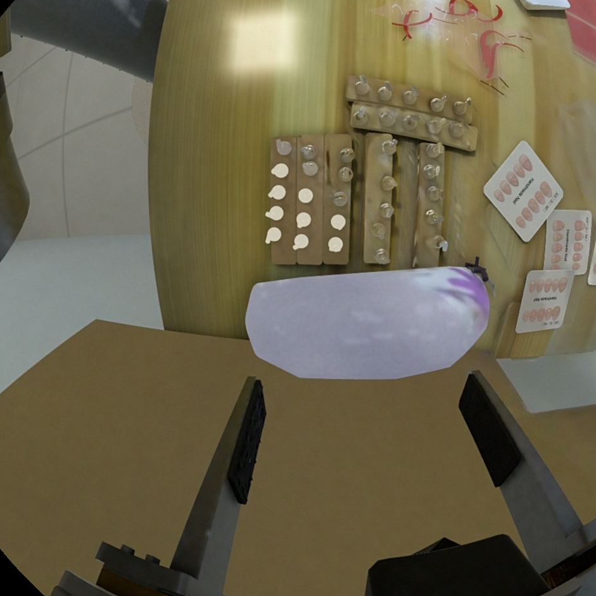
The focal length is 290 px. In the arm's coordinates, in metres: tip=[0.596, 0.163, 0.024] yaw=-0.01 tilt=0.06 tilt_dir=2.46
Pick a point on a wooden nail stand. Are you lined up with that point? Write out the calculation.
Wooden nail stand: pixel (284, 257)
Spot straight below the gripper: (361, 334)
Gap right in the picture ~ -0.063 m
Gap up in the picture ~ 0.029 m
Picture right, in the arm's axes = (cos(yaw), sin(yaw)) = (cos(-0.01), sin(-0.01)) = (1.000, -0.010)
Picture up, in the arm's axes = (-sin(yaw), cos(yaw)) = (0.010, 1.000)
Move = gap right * picture right + gap up * picture up = -0.063 * (1.000, -0.010) + 0.029 * (0.010, 1.000) = (-0.063, 0.030) m
Target = tip + move = (0.596, 0.163) + (-0.063, 0.030) = (0.533, 0.193) m
Distance to move = sqrt((-0.063)**2 + 0.030**2) = 0.070 m
Lined up (within 0.02 m)? 0.070 >= 0.02, so no
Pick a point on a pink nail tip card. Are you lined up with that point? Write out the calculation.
Pink nail tip card: pixel (523, 199)
Spot straight below the gripper: (361, 334)
Gap right in the picture ~ 0.164 m
Gap up in the picture ~ 0.093 m
Picture right, in the arm's axes = (cos(yaw), sin(yaw)) = (cos(-0.01), sin(-0.01)) = (1.000, -0.010)
Picture up, in the arm's axes = (-sin(yaw), cos(yaw)) = (0.010, 1.000)
Move = gap right * picture right + gap up * picture up = 0.164 * (1.000, -0.010) + 0.093 * (0.010, 1.000) = (0.165, 0.091) m
Target = tip + move = (0.596, 0.163) + (0.165, 0.091) = (0.761, 0.254) m
Distance to move = sqrt(0.165**2 + 0.091**2) = 0.188 m
Lined up (within 0.02 m)? 0.188 >= 0.02, so no
